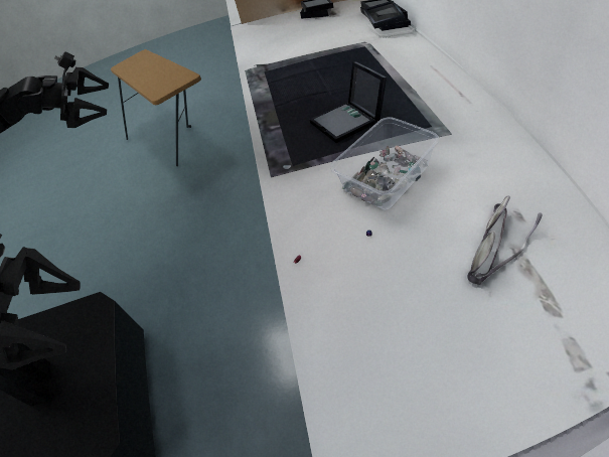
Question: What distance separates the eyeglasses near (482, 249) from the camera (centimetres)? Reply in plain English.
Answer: Approximately 47.8 cm.

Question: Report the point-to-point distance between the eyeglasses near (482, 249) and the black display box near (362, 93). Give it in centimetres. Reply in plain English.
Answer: Around 39.7 cm, point to point.

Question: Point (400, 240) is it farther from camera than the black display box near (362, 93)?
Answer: no

